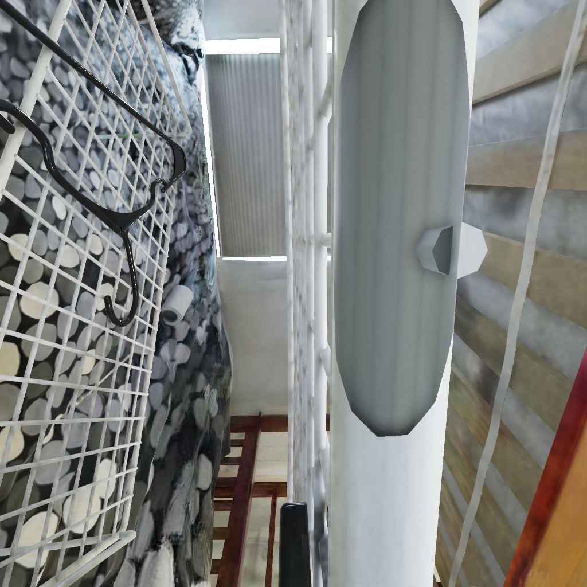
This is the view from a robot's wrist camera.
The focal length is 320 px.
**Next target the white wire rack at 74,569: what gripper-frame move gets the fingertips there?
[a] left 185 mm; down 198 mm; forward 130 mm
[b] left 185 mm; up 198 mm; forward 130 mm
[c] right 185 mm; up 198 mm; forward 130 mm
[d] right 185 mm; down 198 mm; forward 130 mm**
a

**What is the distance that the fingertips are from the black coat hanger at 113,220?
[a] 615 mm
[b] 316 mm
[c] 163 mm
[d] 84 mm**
b

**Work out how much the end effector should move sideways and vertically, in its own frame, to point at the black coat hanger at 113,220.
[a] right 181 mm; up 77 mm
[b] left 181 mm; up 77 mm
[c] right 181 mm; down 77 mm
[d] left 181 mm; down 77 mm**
b

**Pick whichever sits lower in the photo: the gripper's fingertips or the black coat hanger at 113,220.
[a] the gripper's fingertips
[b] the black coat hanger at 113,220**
a

